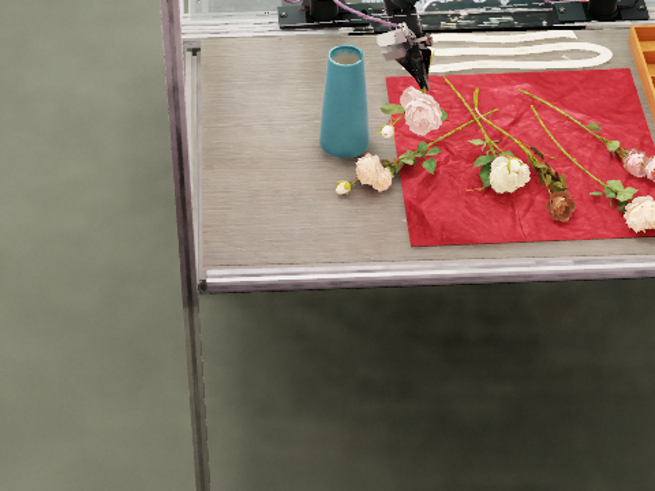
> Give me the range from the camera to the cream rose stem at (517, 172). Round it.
3.4 m
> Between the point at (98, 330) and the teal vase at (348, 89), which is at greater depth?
the point at (98, 330)
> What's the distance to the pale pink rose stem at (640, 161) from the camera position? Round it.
3.5 m
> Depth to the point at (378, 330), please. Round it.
4.2 m
